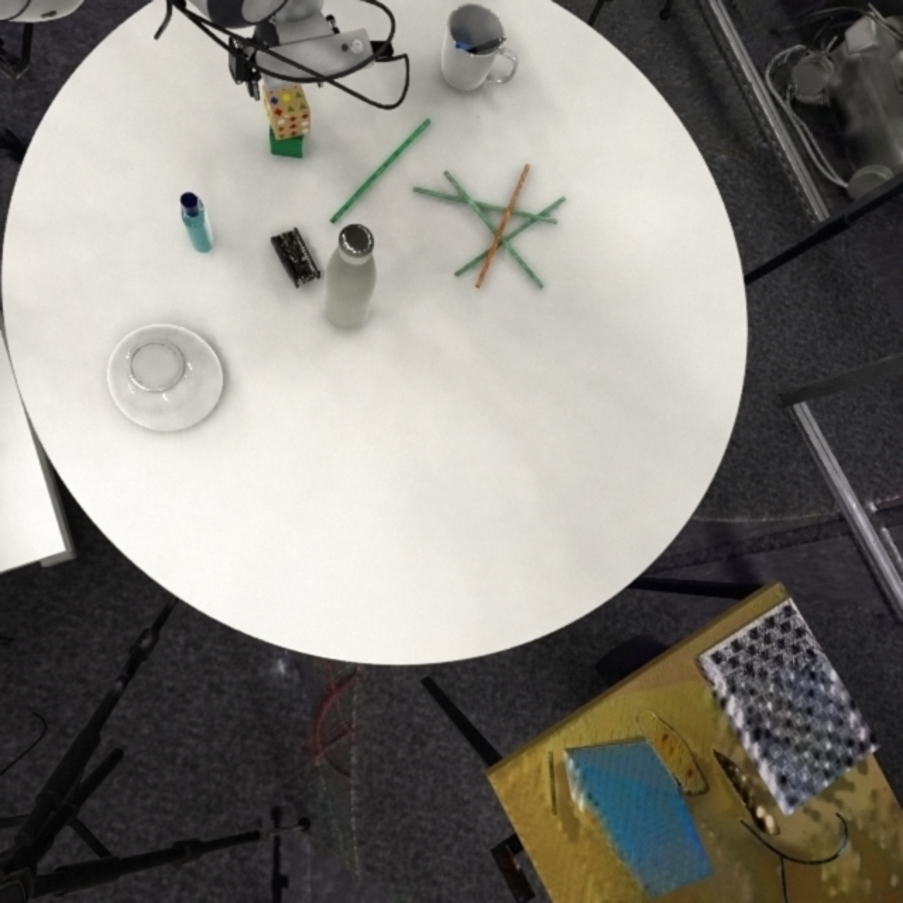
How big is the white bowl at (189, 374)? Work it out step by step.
Actual size ≈ 14.4 cm
Opposite edges: (126, 414), (201, 340)
Size in pixels = √((201 - 126)² + (414 - 340)²) = 105 px
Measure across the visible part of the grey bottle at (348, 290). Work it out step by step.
Actual size ≈ 6.6 cm
Opposite edges: (324, 285), (372, 295)
Size in pixels = √((372 - 324)² + (295 - 285)²) = 49 px
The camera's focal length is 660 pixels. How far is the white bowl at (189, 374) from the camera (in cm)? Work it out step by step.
Depth = focal length × actual size / size in pixels = 660 × 14.4 / 105 = 90.5 cm
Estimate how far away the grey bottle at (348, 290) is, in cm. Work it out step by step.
Depth = focal length × actual size / size in pixels = 660 × 6.6 / 49 = 88.9 cm
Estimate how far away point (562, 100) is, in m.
1.167
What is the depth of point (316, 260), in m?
1.034
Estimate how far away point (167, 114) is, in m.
1.015
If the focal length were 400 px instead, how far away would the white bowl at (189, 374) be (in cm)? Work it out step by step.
Depth = focal length × actual size / size in pixels = 400 × 14.4 / 105 = 54.9 cm
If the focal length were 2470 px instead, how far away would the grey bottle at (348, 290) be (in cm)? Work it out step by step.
Depth = focal length × actual size / size in pixels = 2470 × 6.6 / 49 = 332.7 cm
